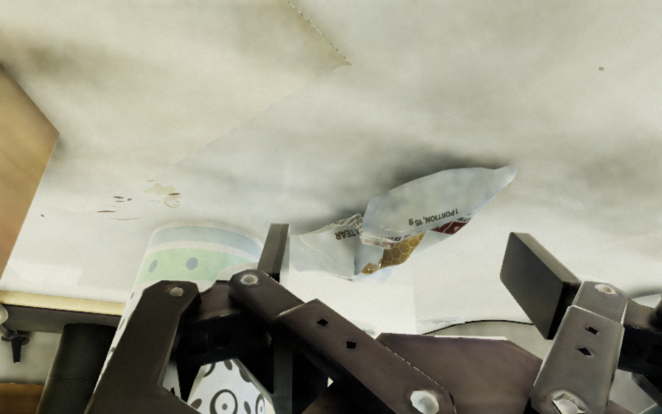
Pointing the fingers straight at the point at (305, 285) calls for a shift of 2 inches left and 3 inches down.
From the fingertips, the distance to the point at (630, 230) comes to 5 inches.
The point at (355, 316) lies roughly 9 inches from the fingertips.
